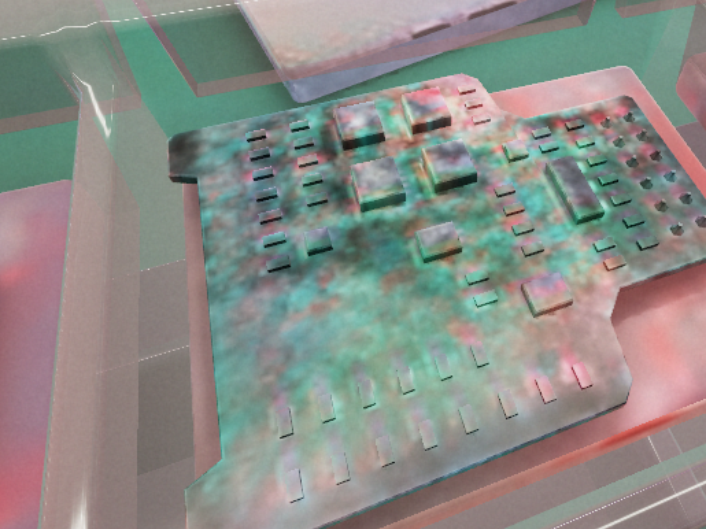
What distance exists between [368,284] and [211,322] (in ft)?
0.057

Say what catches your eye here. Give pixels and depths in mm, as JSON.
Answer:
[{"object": "green circuit board", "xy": [350, 385], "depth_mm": 65}]

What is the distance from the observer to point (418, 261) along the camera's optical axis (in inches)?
2.80

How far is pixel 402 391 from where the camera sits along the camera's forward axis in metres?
0.063

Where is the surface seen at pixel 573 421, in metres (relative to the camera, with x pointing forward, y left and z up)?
(0.059, -0.023, -0.016)

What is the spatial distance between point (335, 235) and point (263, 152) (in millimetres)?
17

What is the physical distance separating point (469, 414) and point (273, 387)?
0.021 metres

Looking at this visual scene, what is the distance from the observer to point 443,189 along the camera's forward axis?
0.075 metres

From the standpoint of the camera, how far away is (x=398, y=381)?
6.5 centimetres

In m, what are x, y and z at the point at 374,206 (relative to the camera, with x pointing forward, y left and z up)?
(0.075, -0.003, 0.008)

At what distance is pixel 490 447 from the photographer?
6.0 centimetres

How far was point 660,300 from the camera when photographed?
71mm

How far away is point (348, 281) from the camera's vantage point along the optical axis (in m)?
0.071

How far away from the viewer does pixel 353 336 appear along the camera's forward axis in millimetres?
68
